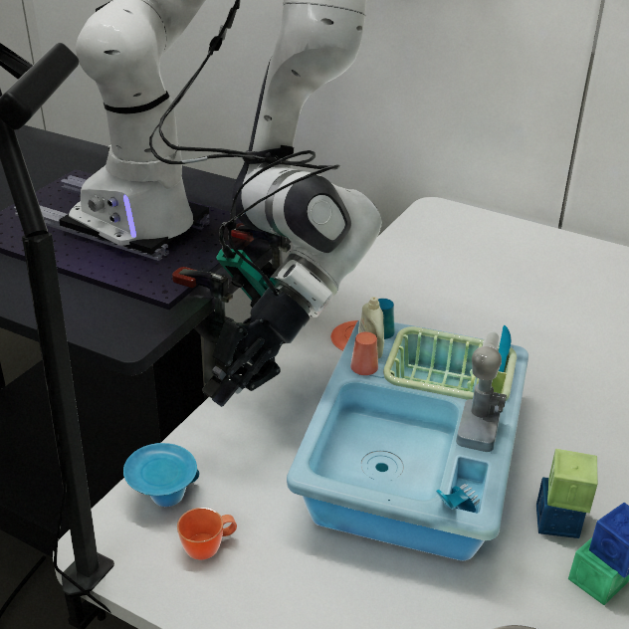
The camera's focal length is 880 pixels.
Q1. How far apart, point to point, are the surface at (628, 70) and the yellow green dish basket at pixel (388, 376) (inches)?
A1. They're about 31.9 inches apart.

Q2. camera-to-yellow green dish basket at pixel (388, 376) minus camera-to-surface at (74, 499) (inches)?
A2. Looks like 9.8 inches.

Q3. How far is the grey toy faucet at pixel (487, 419) from me, looking through this camera (inches)?
A3. Maybe 47.0 inches.

Q4. From this vantage point, how far off is the dark blue block at pixel (549, 522) (inches)?
A4. Depth: 45.8 inches.

